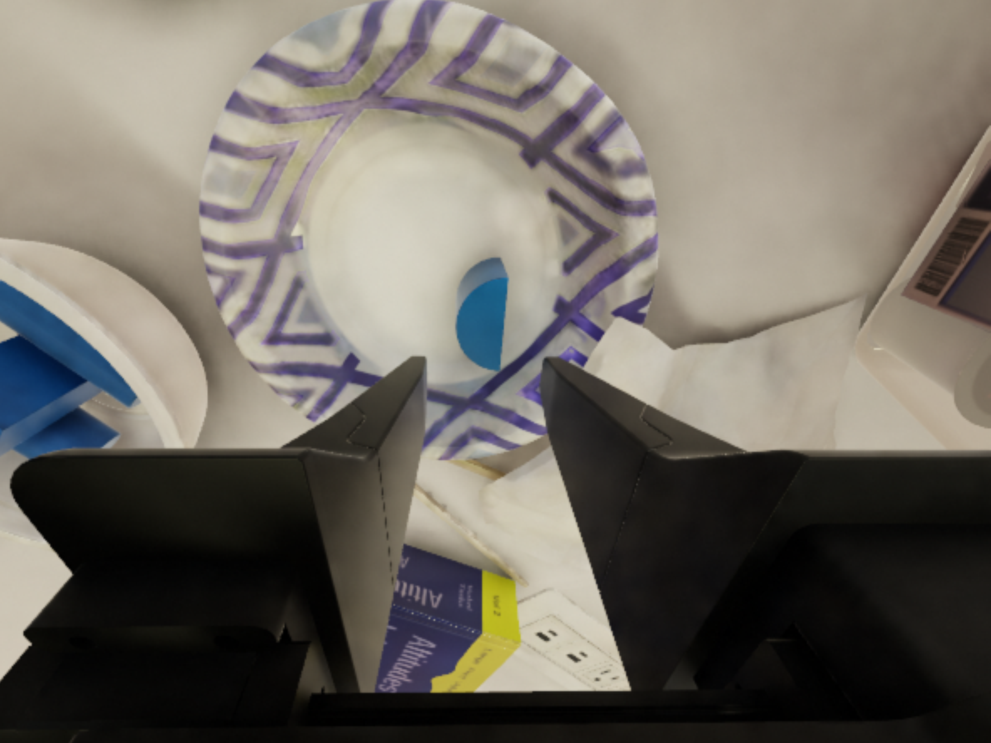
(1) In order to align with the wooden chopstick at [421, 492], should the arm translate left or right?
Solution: Left.
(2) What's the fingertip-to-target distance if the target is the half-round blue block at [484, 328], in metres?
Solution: 0.037 metres.
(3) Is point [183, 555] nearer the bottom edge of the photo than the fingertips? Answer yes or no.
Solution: Yes.
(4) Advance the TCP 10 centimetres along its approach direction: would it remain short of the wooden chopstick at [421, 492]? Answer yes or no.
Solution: No.
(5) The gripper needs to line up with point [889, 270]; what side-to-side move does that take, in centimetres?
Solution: Right by 16.1 centimetres.
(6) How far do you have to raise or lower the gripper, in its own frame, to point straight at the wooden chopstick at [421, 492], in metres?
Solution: Down by 0.117 metres.
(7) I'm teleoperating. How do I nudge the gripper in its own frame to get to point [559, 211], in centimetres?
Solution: Right by 3.0 centimetres / up by 3.4 centimetres / forward by 5.7 centimetres.
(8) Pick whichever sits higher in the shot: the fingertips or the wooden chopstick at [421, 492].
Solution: The fingertips.
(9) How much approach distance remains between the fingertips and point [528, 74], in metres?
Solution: 0.032 metres.
